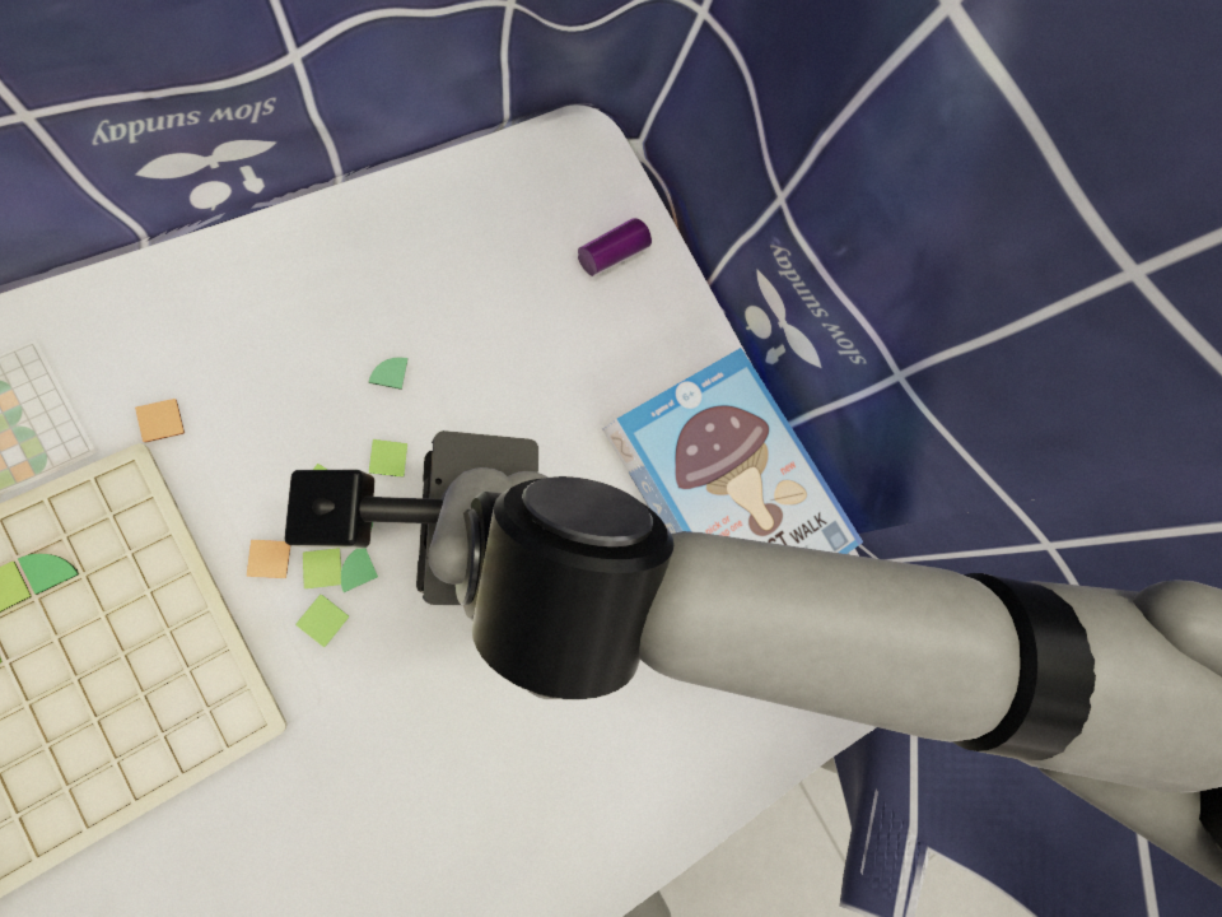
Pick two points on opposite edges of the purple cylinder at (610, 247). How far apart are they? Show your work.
Real size ≈ 6.3 cm
Edges: (581, 264), (648, 228)
Size in pixels = √((648 − 581)² + (264 − 228)²) = 76 px
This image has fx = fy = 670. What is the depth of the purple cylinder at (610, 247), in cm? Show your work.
Distance = focal length × real size ÷ size in pixels = 670 × 6.3 ÷ 76 = 55.5 cm
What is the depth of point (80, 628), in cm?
43.3
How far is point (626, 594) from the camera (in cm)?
21.0
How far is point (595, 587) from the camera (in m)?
0.205
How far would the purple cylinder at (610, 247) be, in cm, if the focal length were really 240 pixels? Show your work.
Distance = focal length × real size ÷ size in pixels = 240 × 6.3 ÷ 76 = 19.9 cm
